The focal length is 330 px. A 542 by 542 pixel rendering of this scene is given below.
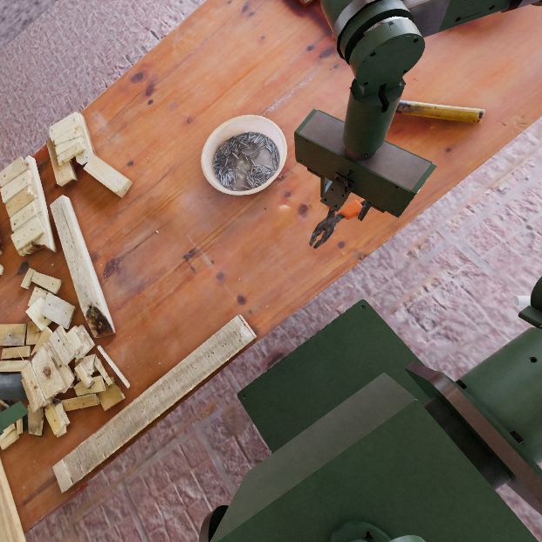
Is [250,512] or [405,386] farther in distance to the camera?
[405,386]

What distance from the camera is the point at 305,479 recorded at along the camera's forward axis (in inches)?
15.28

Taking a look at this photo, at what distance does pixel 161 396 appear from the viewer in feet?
2.025

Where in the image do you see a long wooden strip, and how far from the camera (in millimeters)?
(223, 339), 616 millimeters

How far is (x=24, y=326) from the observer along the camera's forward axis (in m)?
0.690

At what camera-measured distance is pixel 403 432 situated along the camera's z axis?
38.3cm

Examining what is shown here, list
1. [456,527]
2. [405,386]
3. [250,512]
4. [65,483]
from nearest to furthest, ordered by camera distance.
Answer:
[456,527], [250,512], [65,483], [405,386]

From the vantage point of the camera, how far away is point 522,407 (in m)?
0.419

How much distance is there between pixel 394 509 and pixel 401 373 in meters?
0.761

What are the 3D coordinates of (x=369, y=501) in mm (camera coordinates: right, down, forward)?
(84, 211, 380)

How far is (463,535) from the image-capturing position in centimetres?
36.9

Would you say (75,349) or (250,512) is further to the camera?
(75,349)

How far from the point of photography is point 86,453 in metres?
0.622

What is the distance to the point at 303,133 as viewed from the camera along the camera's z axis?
40.3cm

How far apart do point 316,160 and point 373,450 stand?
12.80 inches

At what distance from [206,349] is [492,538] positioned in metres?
0.404

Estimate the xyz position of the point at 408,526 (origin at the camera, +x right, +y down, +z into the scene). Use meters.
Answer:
(0.115, 0.224, 0.374)

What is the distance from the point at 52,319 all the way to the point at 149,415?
300mm
